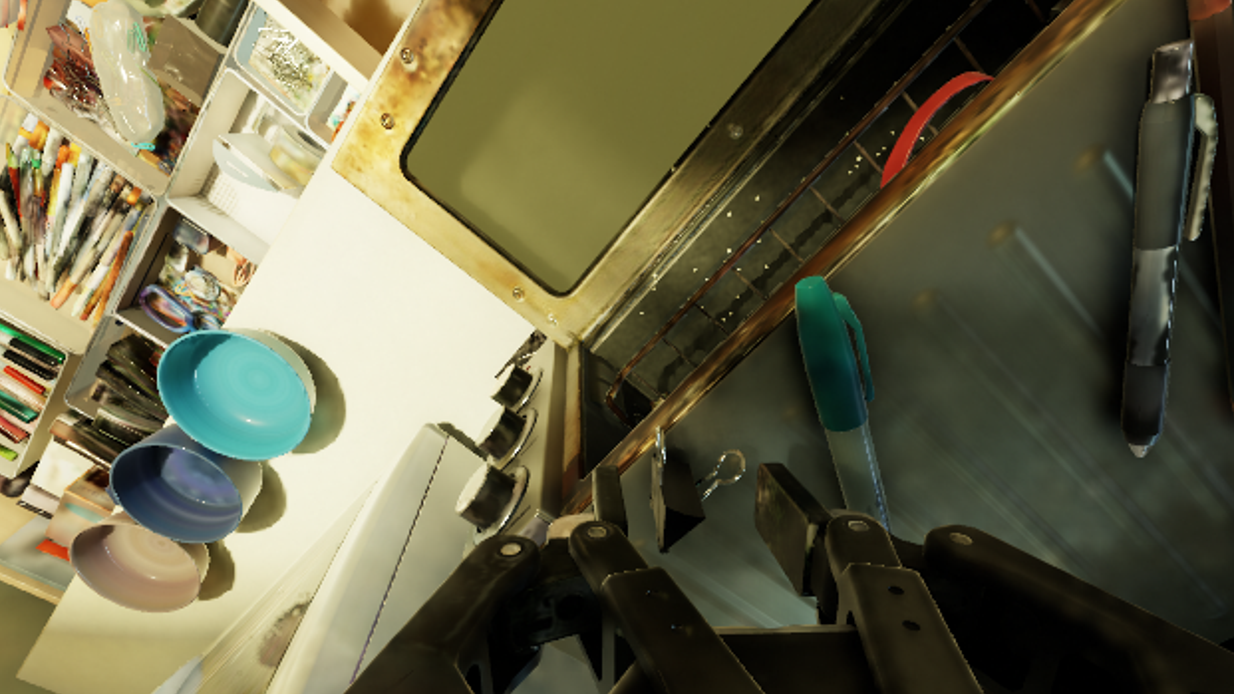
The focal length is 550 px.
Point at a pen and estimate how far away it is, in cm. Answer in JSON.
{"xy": [1177, 118], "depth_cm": 14.8}
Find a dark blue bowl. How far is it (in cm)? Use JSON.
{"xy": [159, 486], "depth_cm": 51.1}
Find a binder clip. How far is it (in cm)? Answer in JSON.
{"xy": [672, 478], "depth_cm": 20.3}
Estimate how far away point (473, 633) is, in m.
0.092
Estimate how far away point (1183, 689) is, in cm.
7.5
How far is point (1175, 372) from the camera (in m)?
0.198
